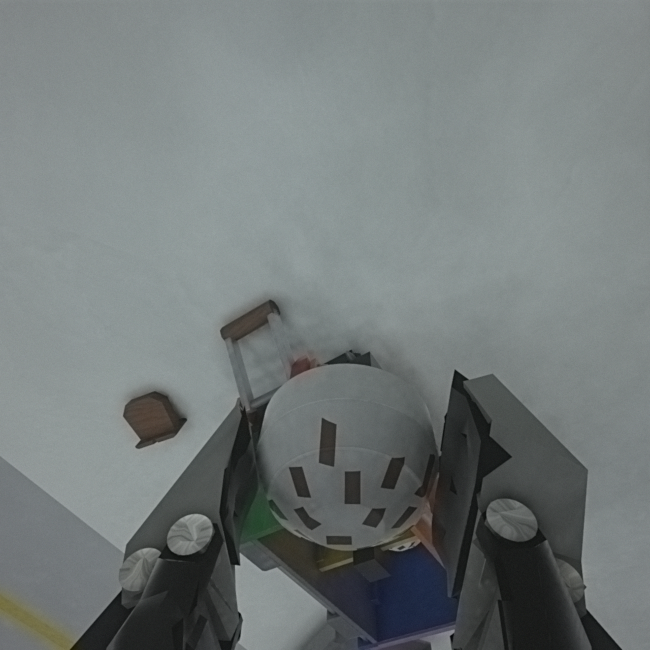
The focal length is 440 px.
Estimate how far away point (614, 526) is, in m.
0.431
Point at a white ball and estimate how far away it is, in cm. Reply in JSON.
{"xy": [318, 450], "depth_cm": 9.9}
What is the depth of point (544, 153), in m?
0.257
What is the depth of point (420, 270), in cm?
29.8
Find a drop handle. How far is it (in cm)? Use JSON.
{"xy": [272, 316], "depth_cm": 30.2}
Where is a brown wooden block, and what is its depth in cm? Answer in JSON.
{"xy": [153, 409], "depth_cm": 35.5}
